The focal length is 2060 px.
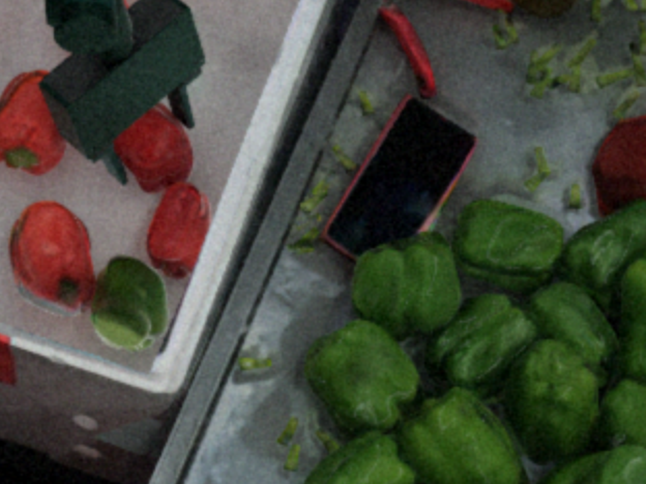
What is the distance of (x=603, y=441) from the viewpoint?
1695 millimetres

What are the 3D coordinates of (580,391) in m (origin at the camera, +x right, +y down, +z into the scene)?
(0.210, 0.122, 1.674)

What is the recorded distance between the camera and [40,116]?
2007 mm

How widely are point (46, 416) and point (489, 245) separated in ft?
1.378

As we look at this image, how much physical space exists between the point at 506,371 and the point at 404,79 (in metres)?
0.327

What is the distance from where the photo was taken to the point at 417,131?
72.93 inches

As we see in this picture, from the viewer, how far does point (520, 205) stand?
1852 millimetres

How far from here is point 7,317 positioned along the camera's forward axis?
6.489ft

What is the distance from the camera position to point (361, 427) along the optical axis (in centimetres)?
168.9

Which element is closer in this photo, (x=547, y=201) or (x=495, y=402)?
(x=495, y=402)

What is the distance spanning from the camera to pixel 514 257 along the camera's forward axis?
1777mm

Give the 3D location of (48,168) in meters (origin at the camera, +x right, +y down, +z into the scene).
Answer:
(-0.270, -0.072, 2.030)

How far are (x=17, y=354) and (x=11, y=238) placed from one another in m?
0.263

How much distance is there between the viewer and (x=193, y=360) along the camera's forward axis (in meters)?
1.778

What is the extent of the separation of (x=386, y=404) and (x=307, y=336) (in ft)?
0.377

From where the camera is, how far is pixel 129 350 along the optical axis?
194.5 cm

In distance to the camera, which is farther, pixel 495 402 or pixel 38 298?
pixel 38 298

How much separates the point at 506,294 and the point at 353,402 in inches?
7.81

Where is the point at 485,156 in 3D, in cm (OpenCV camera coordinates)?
(14.8, -7.8, 187.4)

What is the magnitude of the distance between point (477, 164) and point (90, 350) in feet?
1.361
